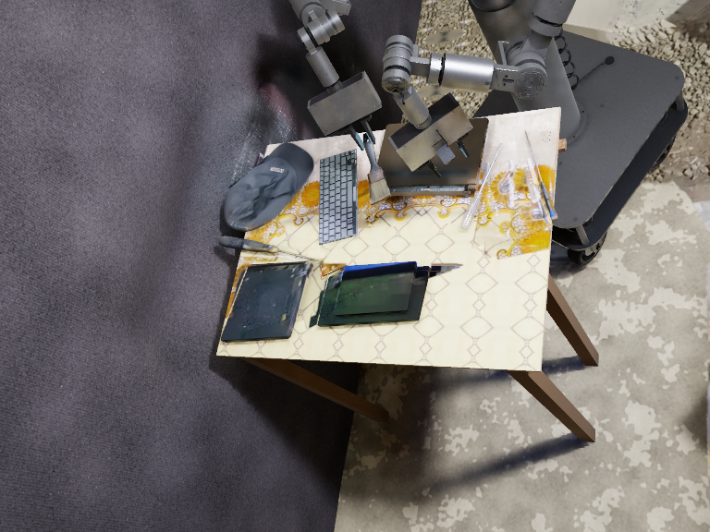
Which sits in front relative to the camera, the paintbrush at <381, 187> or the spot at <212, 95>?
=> The paintbrush at <381, 187> is in front.
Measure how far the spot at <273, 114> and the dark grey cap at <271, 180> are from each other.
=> Roughly 0.30 metres.
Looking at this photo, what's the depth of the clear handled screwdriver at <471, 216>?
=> About 1.55 metres.
